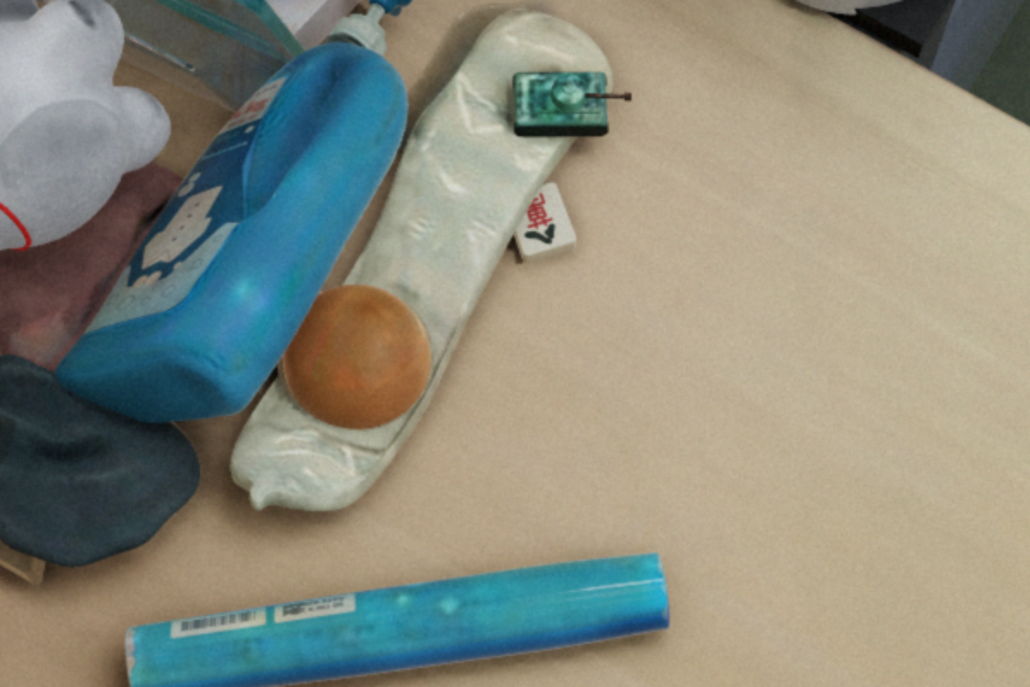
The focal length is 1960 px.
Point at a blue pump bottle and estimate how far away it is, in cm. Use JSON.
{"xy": [276, 230], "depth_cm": 105.3}
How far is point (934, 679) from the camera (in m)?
1.10
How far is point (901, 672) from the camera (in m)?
1.10
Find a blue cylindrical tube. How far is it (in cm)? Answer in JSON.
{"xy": [357, 644], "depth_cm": 104.6}
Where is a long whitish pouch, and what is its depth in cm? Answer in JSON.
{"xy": [459, 137], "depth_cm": 117.3}
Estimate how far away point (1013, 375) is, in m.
1.17
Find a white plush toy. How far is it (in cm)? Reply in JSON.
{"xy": [7, 133], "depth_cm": 102.7}
